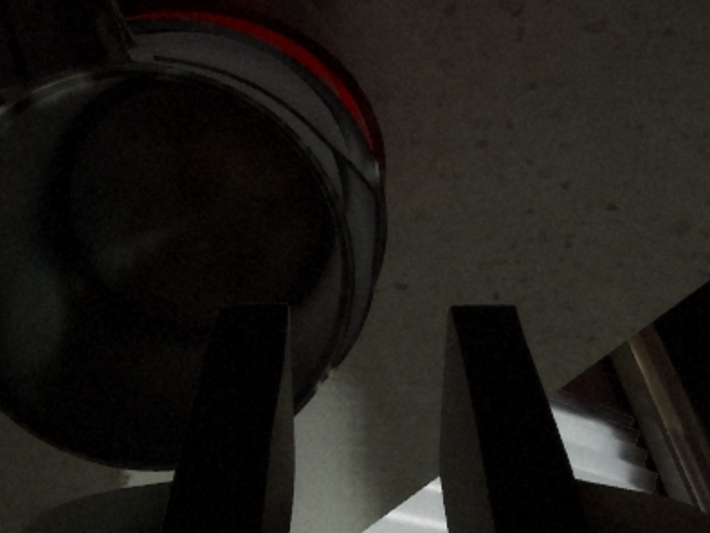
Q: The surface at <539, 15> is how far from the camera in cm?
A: 18.8 centimeters
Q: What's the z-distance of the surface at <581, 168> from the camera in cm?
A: 22.1 centimeters
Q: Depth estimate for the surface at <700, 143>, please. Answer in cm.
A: 22.1 centimeters
